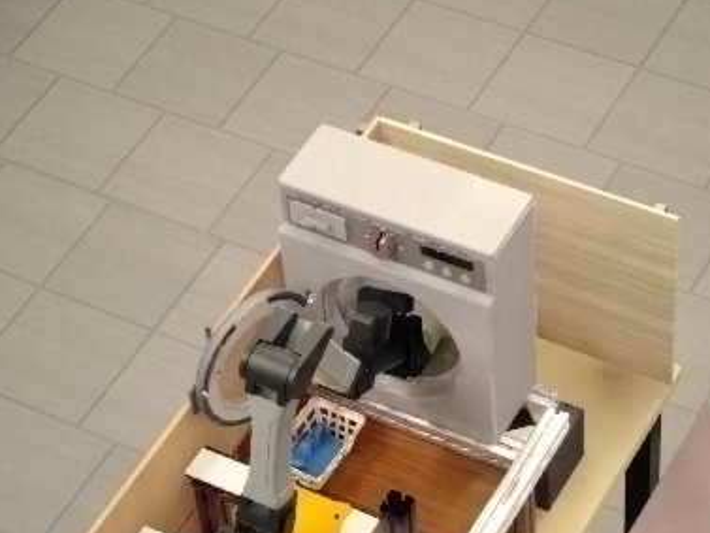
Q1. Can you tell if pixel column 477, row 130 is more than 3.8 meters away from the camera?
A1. yep

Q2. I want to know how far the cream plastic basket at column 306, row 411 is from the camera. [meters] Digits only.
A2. 4.04

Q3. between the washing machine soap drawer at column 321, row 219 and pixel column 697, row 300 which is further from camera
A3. pixel column 697, row 300

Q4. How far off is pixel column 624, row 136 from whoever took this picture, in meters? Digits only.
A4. 5.74

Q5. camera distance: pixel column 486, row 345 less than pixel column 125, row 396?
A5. yep

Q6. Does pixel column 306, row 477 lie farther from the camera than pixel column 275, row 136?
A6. nope

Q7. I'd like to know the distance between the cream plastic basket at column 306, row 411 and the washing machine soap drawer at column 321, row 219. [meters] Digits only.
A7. 0.39

